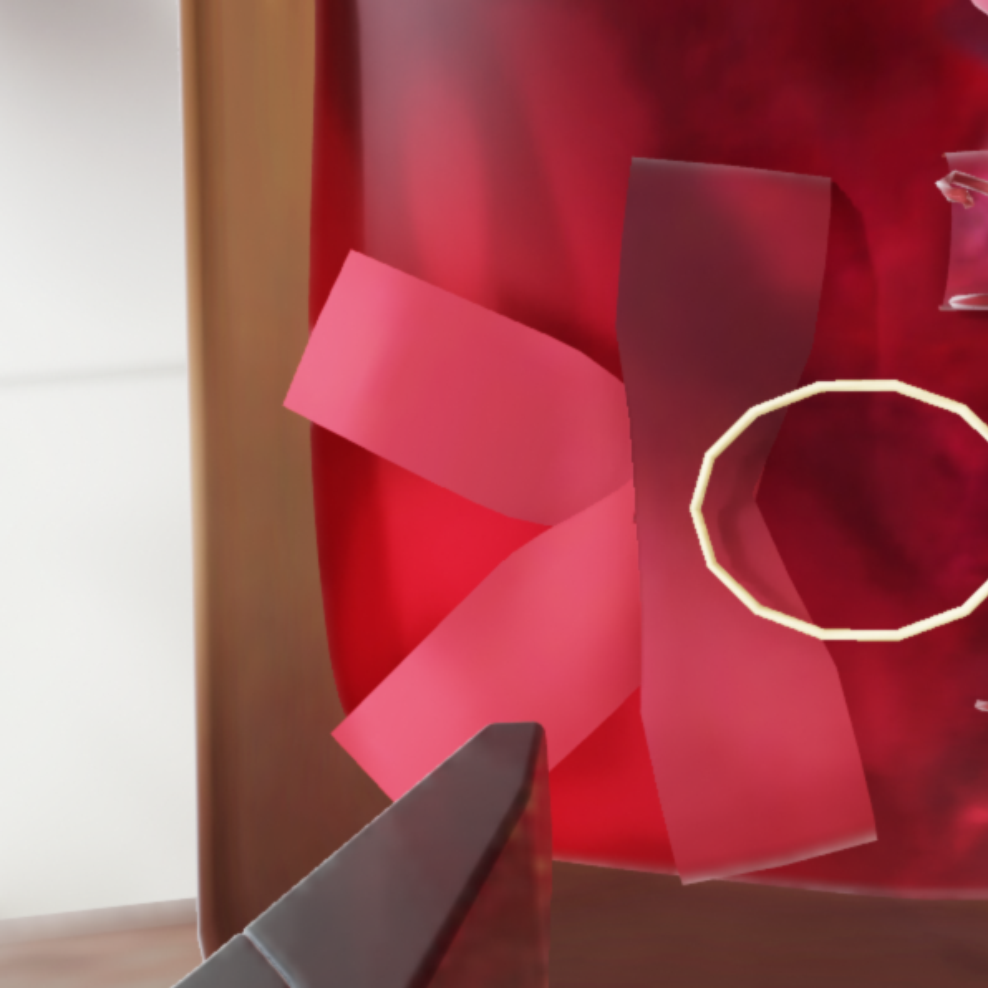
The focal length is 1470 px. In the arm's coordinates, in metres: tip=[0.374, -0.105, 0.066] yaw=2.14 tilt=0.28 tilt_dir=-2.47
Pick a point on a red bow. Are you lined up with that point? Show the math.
Red bow: at (629, 531)
Spot straight below the gripper: (787, 719)
Error right in the picture ≈ -0.014 m
Error up in the picture ≈ 0.016 m
Picture right, in the arm's axes = (cos(yaw), sin(yaw)) = (cos(2.14), sin(2.14)) = (-0.539, 0.842)
Picture up, in the arm's axes = (-sin(yaw), cos(yaw)) = (-0.842, -0.539)
Move = error right × picture right + error up × picture up = -0.014 × (-0.539, 0.842) + 0.016 × (-0.842, -0.539) = (-0.006, -0.020) m
New position = tip + move = (0.374, -0.105) + (-0.006, -0.020) = (0.368, -0.125) m
Distance to move = √((-0.006)² + (-0.020)²) = 0.021 m
Lined up (within 0.02 m)? 0.021 ≥ 0.02, so no
